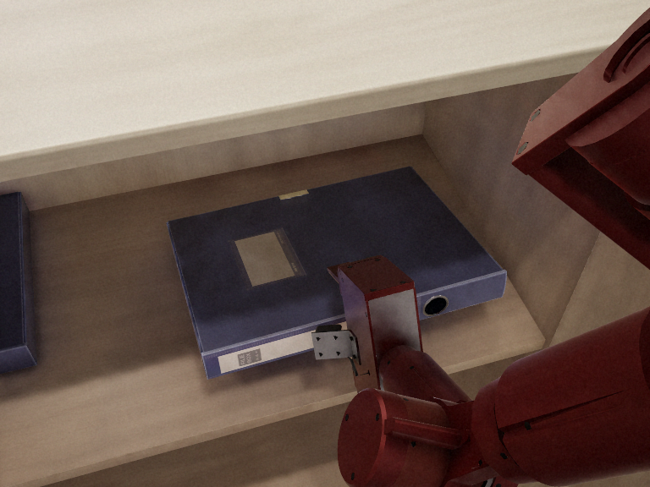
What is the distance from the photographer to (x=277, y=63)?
0.435 meters

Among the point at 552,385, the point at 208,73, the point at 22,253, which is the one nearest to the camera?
the point at 552,385

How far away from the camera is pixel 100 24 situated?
0.460 metres

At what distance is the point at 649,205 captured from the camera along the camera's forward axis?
21.4cm

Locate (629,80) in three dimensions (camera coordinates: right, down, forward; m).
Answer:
(0.083, -0.044, 0.197)

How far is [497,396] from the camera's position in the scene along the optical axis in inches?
14.26

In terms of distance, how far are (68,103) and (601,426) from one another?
1.051 feet

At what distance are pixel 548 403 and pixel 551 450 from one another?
0.022 meters

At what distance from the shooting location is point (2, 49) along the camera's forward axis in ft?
1.448

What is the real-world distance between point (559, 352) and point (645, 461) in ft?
0.192

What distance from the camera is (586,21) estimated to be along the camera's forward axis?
47.0 cm

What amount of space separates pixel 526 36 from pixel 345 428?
27.2cm

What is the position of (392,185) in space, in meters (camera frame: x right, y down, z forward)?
(0.082, -0.071, 0.885)

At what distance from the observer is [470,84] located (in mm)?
442

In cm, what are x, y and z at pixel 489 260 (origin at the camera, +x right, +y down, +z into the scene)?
(17.1, 1.8, 75.0)

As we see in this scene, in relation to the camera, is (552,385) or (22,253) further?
(22,253)

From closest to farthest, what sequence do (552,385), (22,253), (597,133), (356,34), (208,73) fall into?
(597,133) → (552,385) → (208,73) → (356,34) → (22,253)

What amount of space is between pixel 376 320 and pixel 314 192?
33.5 centimetres

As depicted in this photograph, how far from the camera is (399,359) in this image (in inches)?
22.16

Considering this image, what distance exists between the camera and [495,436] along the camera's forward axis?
36.4 centimetres

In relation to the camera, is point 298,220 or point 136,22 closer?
point 136,22

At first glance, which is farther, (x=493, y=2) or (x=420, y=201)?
(x=420, y=201)

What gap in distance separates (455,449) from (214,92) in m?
0.250
